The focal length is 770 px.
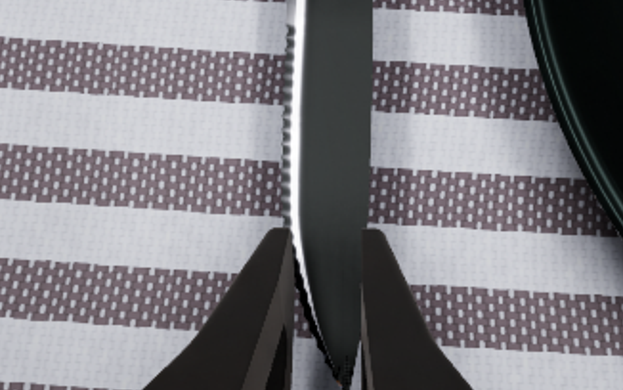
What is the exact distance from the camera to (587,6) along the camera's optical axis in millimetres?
142

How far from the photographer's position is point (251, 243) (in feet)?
0.487

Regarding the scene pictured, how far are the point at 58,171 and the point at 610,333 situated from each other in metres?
0.111

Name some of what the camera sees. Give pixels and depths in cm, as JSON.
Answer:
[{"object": "knife", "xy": [323, 215], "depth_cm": 12.7}]

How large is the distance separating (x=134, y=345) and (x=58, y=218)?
0.095 ft

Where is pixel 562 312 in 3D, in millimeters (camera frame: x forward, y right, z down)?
(141, 47, 22)

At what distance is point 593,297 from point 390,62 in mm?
61

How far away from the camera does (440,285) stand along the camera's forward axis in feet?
0.473

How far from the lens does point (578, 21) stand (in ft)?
0.459

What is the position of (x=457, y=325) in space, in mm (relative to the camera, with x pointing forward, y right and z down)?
(142, 27, 25)

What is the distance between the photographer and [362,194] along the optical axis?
12.7 cm

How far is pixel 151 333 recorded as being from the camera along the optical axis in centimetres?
14.5

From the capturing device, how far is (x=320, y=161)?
129 mm

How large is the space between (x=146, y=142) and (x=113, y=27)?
0.086ft

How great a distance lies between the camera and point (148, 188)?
6.01 inches
